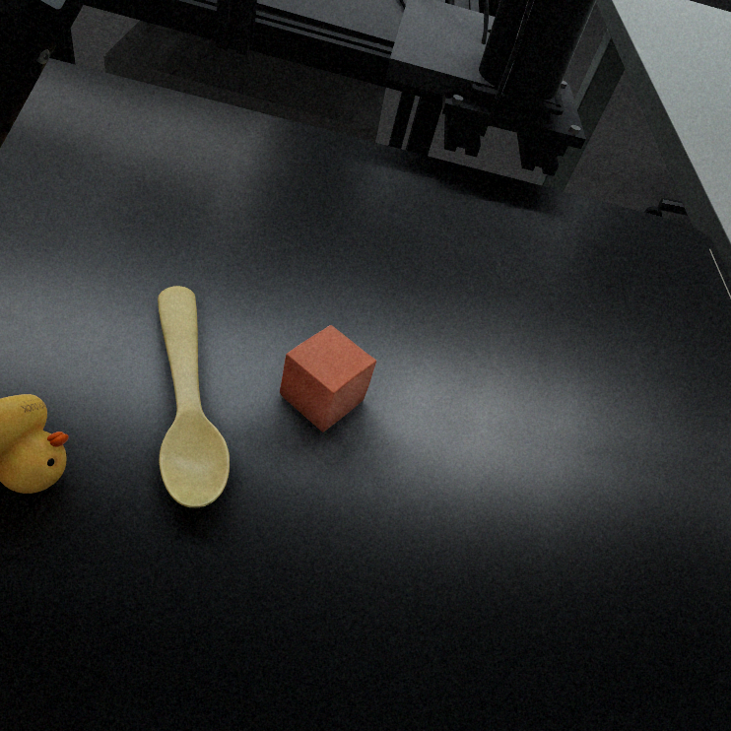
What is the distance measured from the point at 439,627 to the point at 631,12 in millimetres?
1073

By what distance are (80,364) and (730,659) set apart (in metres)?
0.359

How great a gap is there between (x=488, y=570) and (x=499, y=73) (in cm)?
40.7

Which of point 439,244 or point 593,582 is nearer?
point 593,582

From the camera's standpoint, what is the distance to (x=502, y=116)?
0.524m

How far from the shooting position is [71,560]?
0.872 feet

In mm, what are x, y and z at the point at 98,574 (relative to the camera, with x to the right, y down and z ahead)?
(-113, 89, 264)

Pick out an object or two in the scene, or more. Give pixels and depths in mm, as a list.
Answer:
- yellow spoon (192, 435): 312 mm
- yellow rubber duck (15, 453): 263 mm
- salmon orange block (337, 375): 319 mm

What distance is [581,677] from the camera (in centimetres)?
27.7

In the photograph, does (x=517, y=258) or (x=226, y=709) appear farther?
(x=517, y=258)

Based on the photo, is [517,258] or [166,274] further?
[517,258]

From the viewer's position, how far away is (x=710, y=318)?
48.5 centimetres

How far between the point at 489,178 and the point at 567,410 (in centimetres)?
26.3

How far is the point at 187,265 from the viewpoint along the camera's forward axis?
403mm

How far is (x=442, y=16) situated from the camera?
0.617 metres

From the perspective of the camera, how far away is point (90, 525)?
0.277m

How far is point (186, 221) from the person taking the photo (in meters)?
0.433

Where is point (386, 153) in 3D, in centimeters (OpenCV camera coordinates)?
(1.9, -18.9, 55.4)
